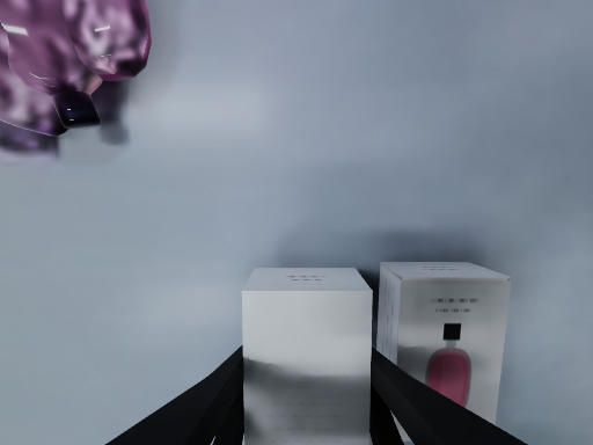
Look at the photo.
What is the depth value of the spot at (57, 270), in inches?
5.5 in

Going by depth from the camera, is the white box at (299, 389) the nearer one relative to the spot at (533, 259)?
yes

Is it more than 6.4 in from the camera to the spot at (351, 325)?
no

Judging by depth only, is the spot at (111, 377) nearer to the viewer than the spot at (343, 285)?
no

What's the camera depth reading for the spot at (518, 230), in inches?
5.3 in

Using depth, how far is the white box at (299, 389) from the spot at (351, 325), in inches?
1.2 in

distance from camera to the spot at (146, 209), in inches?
5.3 in

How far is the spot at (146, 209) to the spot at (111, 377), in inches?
3.9 in

